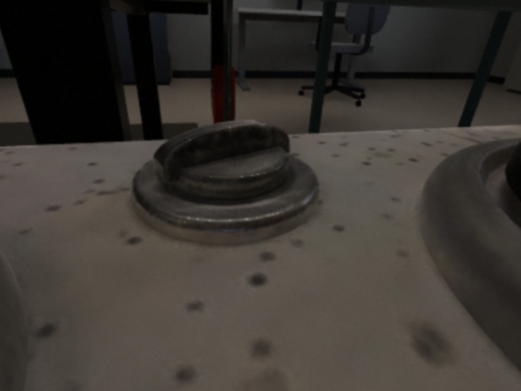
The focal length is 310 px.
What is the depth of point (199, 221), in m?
0.067
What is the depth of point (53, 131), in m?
0.281
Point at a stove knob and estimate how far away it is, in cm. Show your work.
Position in the image: (258, 171)
Edge pixels: (152, 160), (288, 160)
Size in pixels = 288 - 152 = 136 px
Real size ≈ 3.5 cm
Distance from the camera = focal length × real size / size in pixels = 310 × 3.5 / 136 = 8.0 cm
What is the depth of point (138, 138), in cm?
175.3
